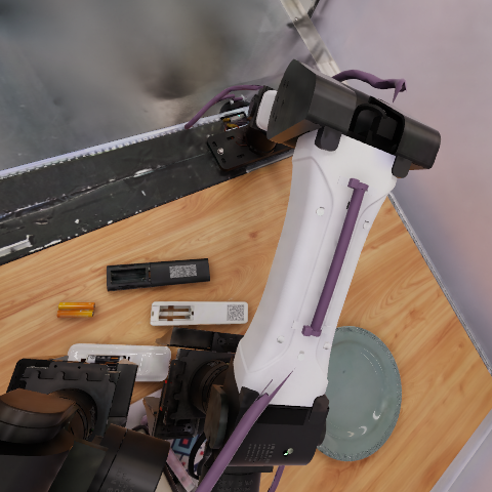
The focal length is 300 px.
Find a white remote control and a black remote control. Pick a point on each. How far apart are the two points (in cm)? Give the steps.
White remote control: pixel (176, 311), depth ~ 47.6 cm
Black remote control: pixel (181, 271), depth ~ 48.9 cm
Difference across the image ~ 6.2 cm
Depth difference = 48.9 - 47.6 = 1.3 cm
Straight-line distance = sqrt(difference across the image**2 + depth difference**2) = sqrt(6.2**2 + 1.3**2) = 6.3 cm
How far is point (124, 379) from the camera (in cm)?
32.7
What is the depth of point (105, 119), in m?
0.513
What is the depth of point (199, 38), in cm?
62.3
